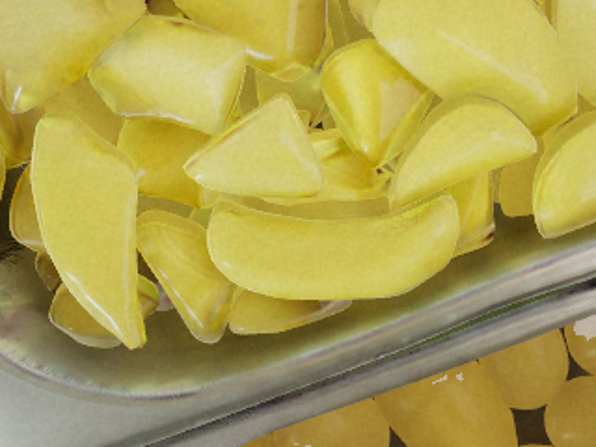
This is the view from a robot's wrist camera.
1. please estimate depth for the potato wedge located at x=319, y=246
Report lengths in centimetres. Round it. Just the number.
18
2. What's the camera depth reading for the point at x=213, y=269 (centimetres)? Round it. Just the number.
20
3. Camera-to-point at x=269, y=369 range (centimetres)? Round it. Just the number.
18
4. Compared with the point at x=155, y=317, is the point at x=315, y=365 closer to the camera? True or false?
True
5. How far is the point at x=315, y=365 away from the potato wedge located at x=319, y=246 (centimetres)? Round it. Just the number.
4
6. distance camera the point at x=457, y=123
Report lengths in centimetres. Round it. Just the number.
18
